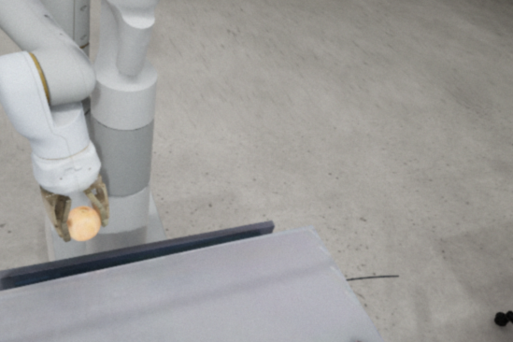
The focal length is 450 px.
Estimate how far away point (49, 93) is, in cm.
59.8
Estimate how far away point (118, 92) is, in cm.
91.5
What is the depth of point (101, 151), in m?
1.032
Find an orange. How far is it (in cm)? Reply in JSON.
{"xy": [78, 227], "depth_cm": 73.0}
